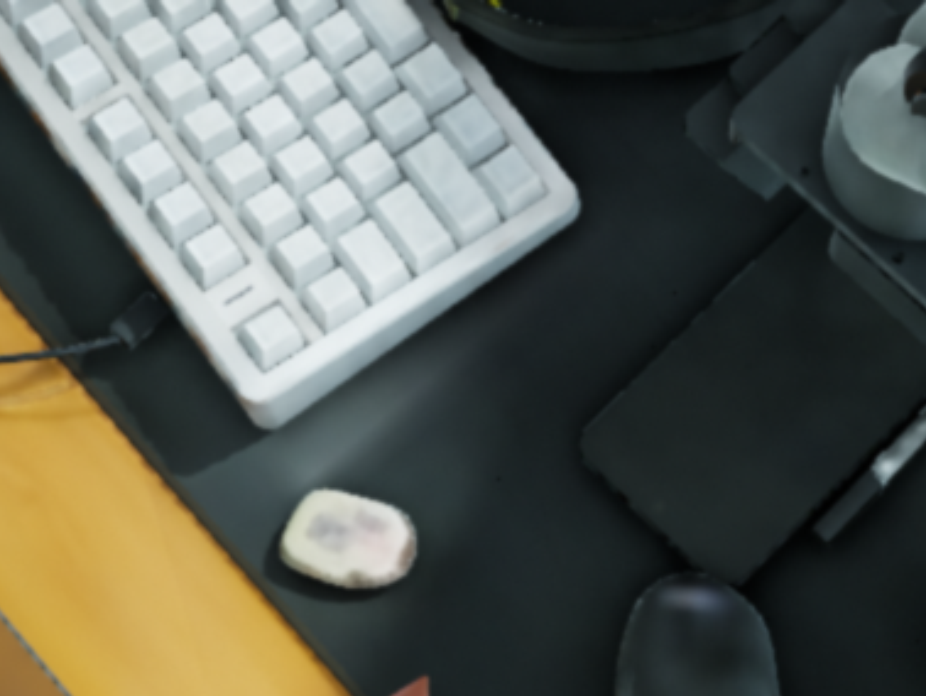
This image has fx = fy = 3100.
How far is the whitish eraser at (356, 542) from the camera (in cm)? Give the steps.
Actual size ≈ 4.5 cm
Endpoints: (286, 525), (413, 557)
Size in pixels = √((413 - 286)² + (557 - 525)²) = 131 px
Depth = focal length × actual size / size in pixels = 3100 × 4.5 / 131 = 106.5 cm
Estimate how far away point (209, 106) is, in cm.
106.2
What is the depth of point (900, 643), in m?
1.054
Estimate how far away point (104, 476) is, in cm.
107.8
